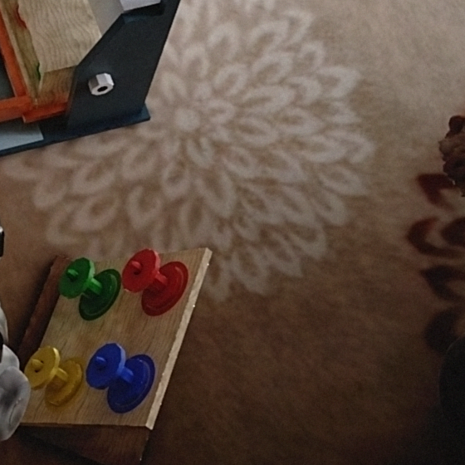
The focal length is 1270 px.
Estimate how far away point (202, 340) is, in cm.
140.4
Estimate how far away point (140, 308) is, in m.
1.275
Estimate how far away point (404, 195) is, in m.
1.510
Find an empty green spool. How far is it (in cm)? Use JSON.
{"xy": [95, 292], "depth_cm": 132.9}
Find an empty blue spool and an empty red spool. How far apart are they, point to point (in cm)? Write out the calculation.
Empty blue spool: pixel (133, 379), depth ≈ 120.9 cm
Empty red spool: pixel (162, 291), depth ≈ 125.5 cm
Offset in the image plane ≈ 8.4 cm
Depth offset = 125.5 − 120.9 = 4.6 cm
Straight-line distance = √(offset in the image plane² + depth offset²) = √(8.4² + 4.6²) = 9.6 cm
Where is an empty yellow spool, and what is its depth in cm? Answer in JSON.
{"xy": [61, 384], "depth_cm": 128.3}
